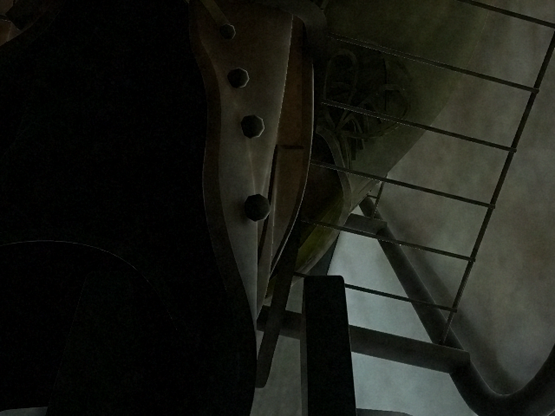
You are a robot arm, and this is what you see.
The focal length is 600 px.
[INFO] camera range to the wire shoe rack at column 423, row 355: 12 inches
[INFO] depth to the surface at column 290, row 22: 7 inches
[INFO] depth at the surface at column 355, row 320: 22 inches
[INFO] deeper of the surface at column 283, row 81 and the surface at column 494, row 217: the surface at column 494, row 217
